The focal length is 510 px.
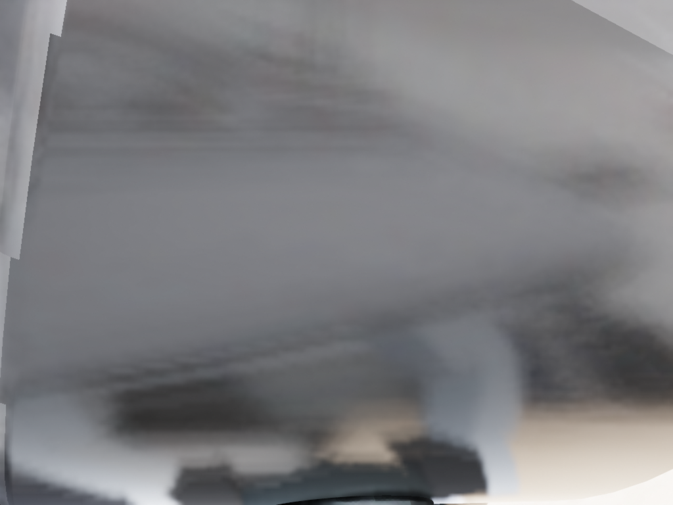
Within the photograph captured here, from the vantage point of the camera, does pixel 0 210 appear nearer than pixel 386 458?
Yes

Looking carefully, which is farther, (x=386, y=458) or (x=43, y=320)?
(x=386, y=458)

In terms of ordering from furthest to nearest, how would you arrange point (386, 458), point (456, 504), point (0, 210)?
point (456, 504)
point (386, 458)
point (0, 210)

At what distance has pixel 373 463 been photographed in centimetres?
5.4

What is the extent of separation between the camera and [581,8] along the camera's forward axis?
0.036 meters

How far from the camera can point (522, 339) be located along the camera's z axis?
4.6cm

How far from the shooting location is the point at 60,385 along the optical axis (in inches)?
1.42

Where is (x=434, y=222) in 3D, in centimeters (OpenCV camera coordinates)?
(0.7, -0.2, 3.7)

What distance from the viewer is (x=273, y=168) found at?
0.105 feet

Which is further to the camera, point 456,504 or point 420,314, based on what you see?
point 456,504

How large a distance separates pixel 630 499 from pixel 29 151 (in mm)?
267

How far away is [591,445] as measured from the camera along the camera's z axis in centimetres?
6.2

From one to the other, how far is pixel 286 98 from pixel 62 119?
12 millimetres

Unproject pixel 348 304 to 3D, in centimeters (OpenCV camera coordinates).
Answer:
(0.1, 0.4, 3.8)

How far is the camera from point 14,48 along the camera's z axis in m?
0.026

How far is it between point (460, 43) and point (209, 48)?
0.016 meters

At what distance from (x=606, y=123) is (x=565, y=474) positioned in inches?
1.96

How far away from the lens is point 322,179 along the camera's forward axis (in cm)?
3.3

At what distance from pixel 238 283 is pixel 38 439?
21 millimetres

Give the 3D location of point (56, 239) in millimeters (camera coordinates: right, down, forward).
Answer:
(-17, -1, 30)

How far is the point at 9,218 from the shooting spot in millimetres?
29

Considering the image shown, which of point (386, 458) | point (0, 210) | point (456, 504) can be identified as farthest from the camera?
point (456, 504)
